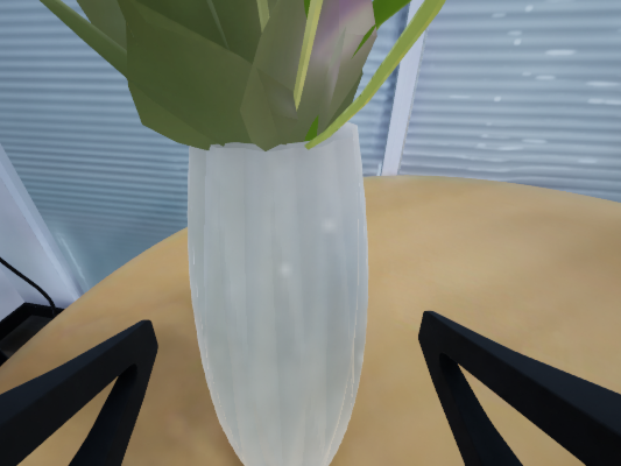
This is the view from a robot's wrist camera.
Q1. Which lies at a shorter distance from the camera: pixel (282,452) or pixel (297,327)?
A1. pixel (297,327)

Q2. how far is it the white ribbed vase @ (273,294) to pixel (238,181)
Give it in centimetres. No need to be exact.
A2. about 3 centimetres

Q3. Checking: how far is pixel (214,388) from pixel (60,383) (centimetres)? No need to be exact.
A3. about 6 centimetres

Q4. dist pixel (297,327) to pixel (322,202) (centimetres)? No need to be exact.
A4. about 4 centimetres

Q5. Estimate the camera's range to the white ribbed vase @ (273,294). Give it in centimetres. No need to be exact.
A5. about 8 centimetres

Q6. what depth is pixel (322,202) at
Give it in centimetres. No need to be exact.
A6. about 7 centimetres

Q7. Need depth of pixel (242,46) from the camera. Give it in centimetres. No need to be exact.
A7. about 5 centimetres

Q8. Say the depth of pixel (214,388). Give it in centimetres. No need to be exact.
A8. about 11 centimetres

